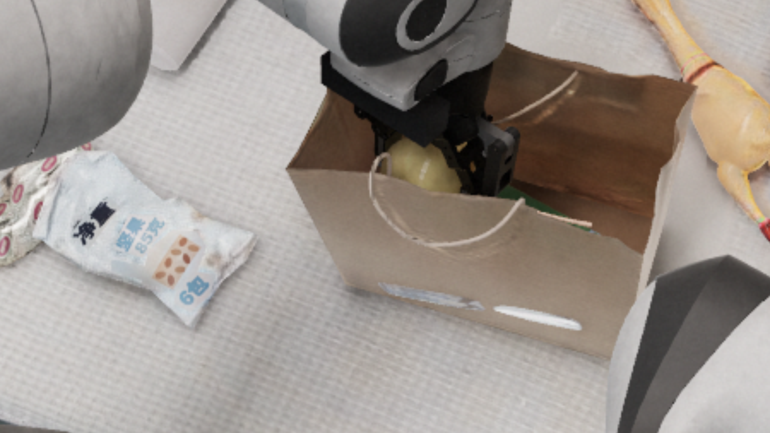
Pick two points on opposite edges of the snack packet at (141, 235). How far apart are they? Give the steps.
True size: about 19.9 cm
Edge pixels: (48, 182), (222, 282)
Apparent size = sqrt((222 - 48)^2 + (282 - 182)^2) = 201 px
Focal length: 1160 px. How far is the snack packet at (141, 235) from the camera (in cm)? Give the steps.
Distance = focal length * true size / apparent size = 1160 * 19.9 / 201 = 114.8 cm
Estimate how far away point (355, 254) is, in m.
1.015
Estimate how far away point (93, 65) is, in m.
0.474
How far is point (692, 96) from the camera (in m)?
0.876
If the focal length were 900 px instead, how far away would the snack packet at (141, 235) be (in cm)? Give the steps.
Distance = focal length * true size / apparent size = 900 * 19.9 / 201 = 89.1 cm
